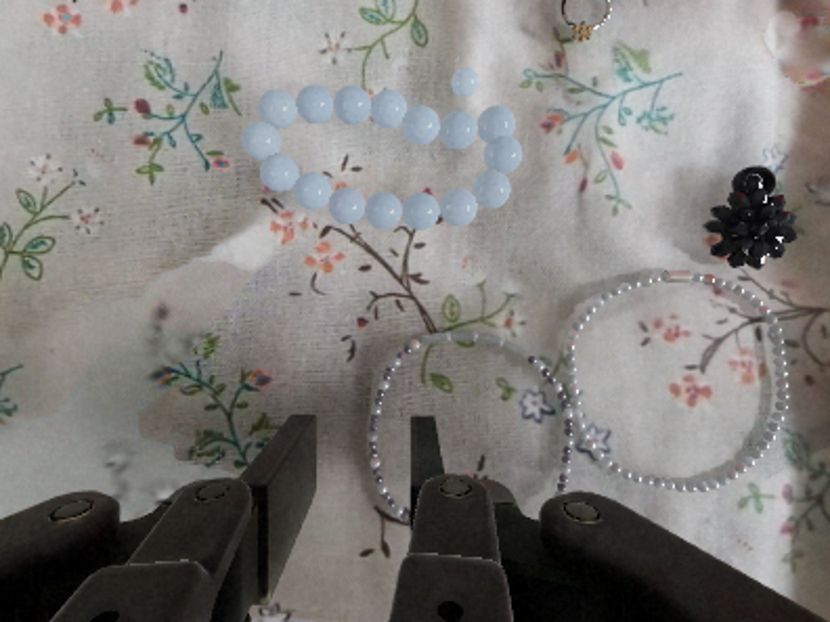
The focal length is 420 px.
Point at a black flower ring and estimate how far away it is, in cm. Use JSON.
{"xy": [747, 243], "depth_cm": 11.7}
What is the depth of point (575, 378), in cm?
11.9
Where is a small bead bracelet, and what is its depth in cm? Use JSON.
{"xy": [600, 300], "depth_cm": 12.1}
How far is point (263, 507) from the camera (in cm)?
7.5
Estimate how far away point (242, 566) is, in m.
0.07
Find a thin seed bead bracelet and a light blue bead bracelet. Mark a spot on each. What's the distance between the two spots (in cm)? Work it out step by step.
Thin seed bead bracelet: pixel (397, 512), depth ~ 12.1 cm
Light blue bead bracelet: pixel (281, 168), depth ~ 12.0 cm
Difference across the image ~ 10.4 cm
Depth difference = 12.1 - 12.0 = 0.1 cm
Total distance = sqrt(difference across the image**2 + depth difference**2) = sqrt(10.4**2 + 0.1**2) = 10.4 cm
